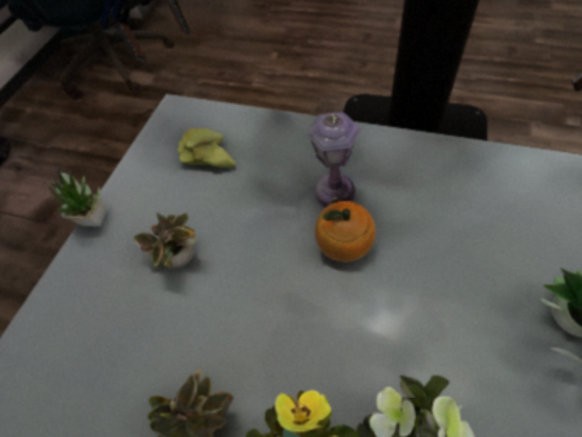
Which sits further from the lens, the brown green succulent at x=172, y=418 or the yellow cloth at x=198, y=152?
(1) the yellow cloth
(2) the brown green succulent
1
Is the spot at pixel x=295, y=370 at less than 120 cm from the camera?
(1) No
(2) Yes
2
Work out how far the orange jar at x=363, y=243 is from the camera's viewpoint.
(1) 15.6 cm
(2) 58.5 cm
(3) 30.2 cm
2
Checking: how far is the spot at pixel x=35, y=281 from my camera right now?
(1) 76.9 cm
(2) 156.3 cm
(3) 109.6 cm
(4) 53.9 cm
2
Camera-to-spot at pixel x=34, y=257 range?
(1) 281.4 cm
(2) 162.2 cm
2
